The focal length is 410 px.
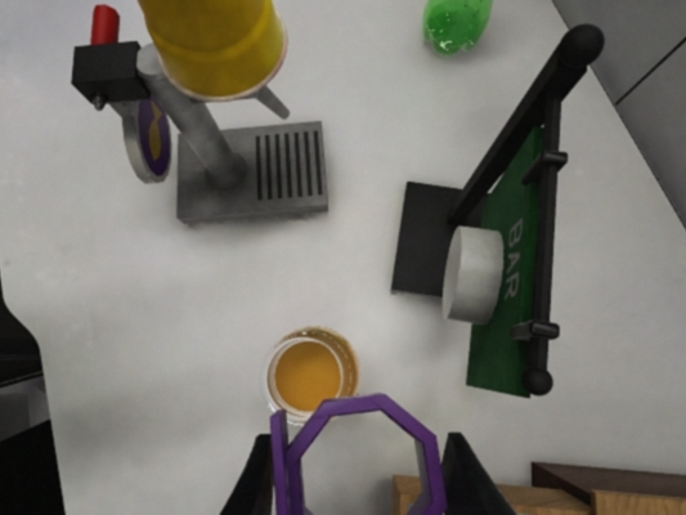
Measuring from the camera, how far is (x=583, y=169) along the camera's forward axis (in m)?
0.391

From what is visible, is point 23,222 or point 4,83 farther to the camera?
point 4,83

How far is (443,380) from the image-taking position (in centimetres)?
34.7

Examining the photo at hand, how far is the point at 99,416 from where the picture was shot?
1.124 ft

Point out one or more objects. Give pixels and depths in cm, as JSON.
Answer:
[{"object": "tap", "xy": [265, 187], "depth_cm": 37.1}, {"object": "purple bottle collar", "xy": [285, 492], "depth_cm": 10.8}, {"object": "sign", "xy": [523, 331], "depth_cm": 16.5}, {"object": "light grey disc", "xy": [478, 265], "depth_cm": 21.8}]

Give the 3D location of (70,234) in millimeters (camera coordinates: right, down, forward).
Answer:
(-255, -21, 382)

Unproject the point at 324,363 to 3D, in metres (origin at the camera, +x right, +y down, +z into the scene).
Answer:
(-0.010, 0.056, 0.219)

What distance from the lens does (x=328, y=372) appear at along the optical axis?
0.713 feet

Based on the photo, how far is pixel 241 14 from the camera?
187 millimetres

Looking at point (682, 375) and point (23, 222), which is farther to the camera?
point (23, 222)

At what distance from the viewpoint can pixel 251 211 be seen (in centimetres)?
36.6

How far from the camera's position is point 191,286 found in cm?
36.9

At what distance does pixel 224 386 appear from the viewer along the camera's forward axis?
34.7 centimetres

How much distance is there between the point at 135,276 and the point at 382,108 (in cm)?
28.2

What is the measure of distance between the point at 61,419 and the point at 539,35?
573 mm

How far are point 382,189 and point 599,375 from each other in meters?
0.240

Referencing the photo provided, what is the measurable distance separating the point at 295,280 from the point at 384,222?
0.317 feet

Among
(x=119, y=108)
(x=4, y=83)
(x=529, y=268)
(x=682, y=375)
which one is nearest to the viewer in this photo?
(x=529, y=268)
